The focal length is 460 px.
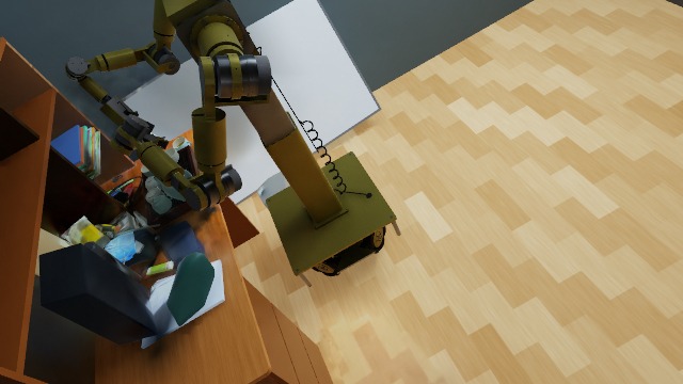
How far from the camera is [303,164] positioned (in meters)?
1.79

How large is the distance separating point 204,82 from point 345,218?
1.11m

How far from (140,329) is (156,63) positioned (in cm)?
97.5

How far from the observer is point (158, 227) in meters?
1.66

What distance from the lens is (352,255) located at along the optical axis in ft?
6.76

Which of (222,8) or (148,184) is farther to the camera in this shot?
(148,184)

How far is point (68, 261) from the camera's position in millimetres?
1252

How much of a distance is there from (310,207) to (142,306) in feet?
2.60

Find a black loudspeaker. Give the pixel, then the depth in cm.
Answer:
(86,276), 120.2 cm

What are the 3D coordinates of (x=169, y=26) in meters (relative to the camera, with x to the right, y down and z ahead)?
(-0.636, -0.613, 1.682)

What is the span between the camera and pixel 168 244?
157.5cm

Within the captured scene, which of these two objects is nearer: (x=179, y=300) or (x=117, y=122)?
(x=179, y=300)

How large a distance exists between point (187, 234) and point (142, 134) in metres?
0.42

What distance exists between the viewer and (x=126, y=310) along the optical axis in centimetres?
127.8

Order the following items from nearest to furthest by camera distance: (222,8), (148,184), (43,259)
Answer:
1. (222,8)
2. (43,259)
3. (148,184)

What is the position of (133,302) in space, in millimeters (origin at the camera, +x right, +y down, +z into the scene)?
(-616, 328, 1352)

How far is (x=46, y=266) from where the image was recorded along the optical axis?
50.15 inches

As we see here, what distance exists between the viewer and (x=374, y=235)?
2.10 meters
